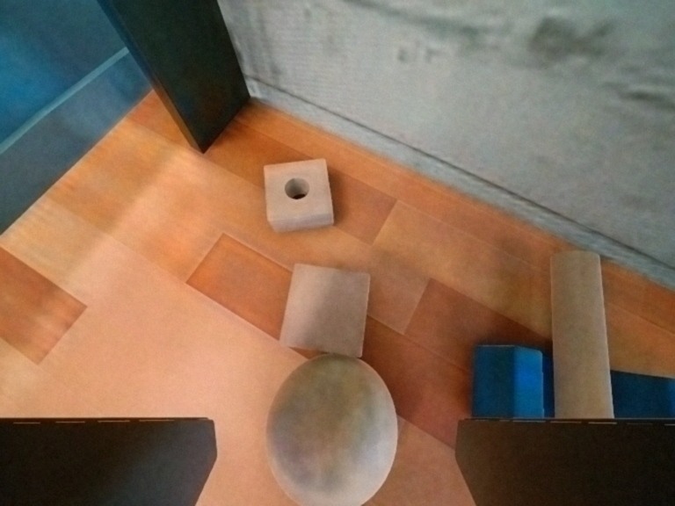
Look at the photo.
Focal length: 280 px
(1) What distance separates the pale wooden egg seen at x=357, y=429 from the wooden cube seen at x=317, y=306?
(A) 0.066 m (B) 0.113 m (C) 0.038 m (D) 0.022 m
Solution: (C) 0.038 m
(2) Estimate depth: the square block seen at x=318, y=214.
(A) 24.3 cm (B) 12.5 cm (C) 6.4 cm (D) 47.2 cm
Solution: (B) 12.5 cm
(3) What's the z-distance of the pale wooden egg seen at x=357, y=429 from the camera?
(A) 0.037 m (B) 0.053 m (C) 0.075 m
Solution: (C) 0.075 m
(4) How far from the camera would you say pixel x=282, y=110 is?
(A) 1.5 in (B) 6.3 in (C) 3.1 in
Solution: (B) 6.3 in
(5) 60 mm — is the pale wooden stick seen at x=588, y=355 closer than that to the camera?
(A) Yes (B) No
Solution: (B) No
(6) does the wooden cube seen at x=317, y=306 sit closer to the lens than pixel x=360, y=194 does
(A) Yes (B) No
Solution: (A) Yes
